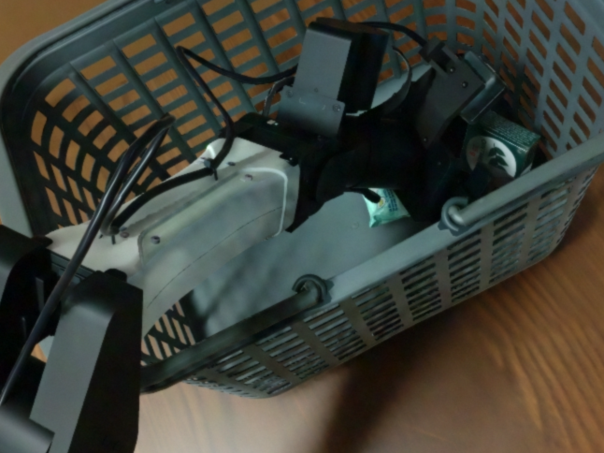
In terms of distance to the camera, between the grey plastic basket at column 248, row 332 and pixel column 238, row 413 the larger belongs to pixel column 238, row 413.
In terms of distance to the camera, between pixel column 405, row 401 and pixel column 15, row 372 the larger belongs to pixel column 405, row 401.
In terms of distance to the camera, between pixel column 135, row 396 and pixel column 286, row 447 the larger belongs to pixel column 286, row 447.
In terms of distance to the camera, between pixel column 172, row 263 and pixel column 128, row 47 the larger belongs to pixel column 128, row 47.
